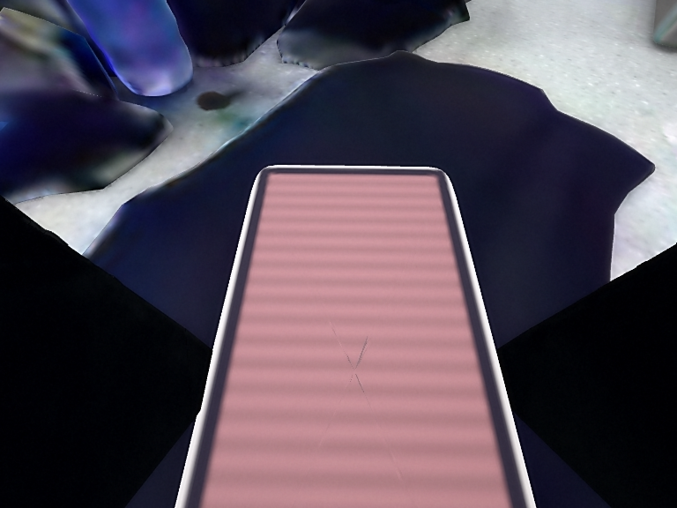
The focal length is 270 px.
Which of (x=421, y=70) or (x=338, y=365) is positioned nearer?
(x=338, y=365)

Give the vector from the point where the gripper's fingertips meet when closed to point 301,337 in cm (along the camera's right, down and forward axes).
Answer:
(-1.6, -0.2, 0.0)

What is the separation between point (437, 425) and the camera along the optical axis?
72 mm

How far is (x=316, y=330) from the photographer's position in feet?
0.276

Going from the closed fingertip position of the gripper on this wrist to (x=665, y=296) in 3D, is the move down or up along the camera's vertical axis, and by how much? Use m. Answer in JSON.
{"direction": "up", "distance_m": 0.021}

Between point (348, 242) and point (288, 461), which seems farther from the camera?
point (348, 242)

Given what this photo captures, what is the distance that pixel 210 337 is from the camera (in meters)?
0.120

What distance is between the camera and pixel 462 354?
81 mm

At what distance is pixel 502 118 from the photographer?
0.198 m

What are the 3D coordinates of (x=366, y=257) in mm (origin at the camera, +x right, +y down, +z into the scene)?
(10, 1, 97)

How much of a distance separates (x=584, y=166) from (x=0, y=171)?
0.362 m

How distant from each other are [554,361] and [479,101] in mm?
211

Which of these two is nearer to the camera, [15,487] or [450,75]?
[15,487]

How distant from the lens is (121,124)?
0.604 ft

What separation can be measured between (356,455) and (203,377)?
4.5cm

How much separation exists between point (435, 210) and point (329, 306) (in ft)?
0.187

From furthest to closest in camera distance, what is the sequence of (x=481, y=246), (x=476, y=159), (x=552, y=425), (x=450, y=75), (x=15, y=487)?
(x=450, y=75)
(x=476, y=159)
(x=481, y=246)
(x=552, y=425)
(x=15, y=487)

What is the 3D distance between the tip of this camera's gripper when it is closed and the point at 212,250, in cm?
9.6

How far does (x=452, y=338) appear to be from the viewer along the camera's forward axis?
8.3 cm

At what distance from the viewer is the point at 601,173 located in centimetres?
17.2

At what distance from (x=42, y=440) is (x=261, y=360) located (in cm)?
4.7

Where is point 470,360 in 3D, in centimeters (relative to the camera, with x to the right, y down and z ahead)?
(3.8, 3.1, 8.0)

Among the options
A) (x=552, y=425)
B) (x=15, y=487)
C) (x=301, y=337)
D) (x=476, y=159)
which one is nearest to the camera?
(x=15, y=487)

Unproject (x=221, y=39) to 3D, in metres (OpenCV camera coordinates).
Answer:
(-0.104, -0.192, 0.245)

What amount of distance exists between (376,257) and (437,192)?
4.1cm

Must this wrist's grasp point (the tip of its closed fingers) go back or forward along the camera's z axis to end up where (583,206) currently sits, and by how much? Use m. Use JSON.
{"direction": "forward", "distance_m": 0.076}

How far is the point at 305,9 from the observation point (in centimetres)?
26.3
